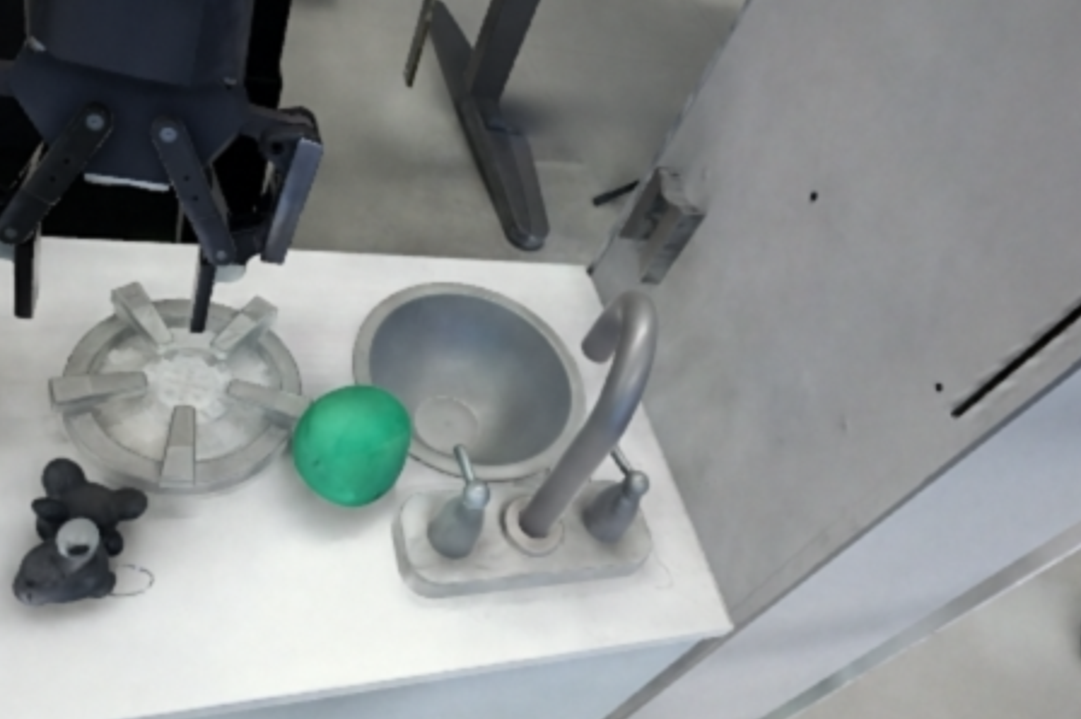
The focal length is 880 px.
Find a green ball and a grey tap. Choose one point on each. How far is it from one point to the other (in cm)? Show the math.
Green ball: at (375, 442), depth ≈ 47.2 cm
Grey tap: at (633, 334), depth ≈ 43.7 cm
Gap in the image plane ≈ 14.6 cm
Depth gap = 47.2 - 43.7 = 3.5 cm
Distance = √(gap in the image plane² + depth gap²) = √(14.6² + 3.5²) = 15.0 cm
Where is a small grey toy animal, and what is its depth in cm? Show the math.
Pixel: (71, 570)
Edges: (75, 461), (84, 600)
Size in pixels = √((84 - 75)² + (600 - 461)²) = 139 px
Actual size ≈ 6.6 cm
Depth = focal length · actual size / size in pixels = 880 · 6.6 / 139 = 41.8 cm
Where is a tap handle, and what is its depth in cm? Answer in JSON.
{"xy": [447, 524], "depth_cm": 47.5}
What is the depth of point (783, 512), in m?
0.502
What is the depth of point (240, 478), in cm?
48.8
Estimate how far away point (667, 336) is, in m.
0.611
